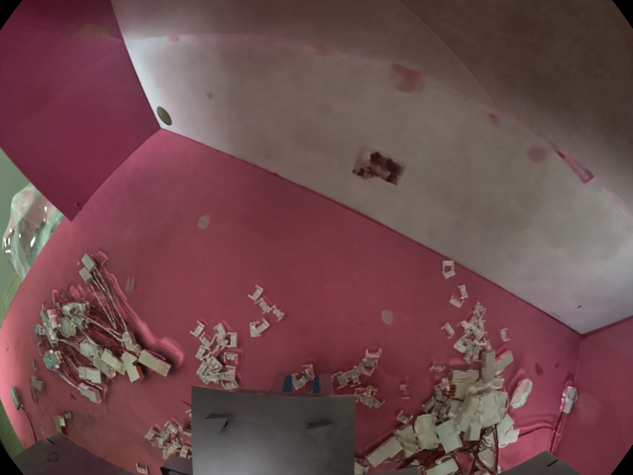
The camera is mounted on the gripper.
The distance from the camera to the single white connector at x=565, y=396 is 14 cm.
The estimated depth of point x=497, y=424 from the camera is 13 cm.
The direct distance between point x=497, y=424 and point x=477, y=349 works out to 7 cm.
Of the two, point x=289, y=444 and point x=477, y=349, the farther is point x=477, y=349.
Looking through the camera, point x=321, y=387 is about 11 cm away.
distance from the single white connector at x=565, y=396 to point x=521, y=397 is roughly 9 cm
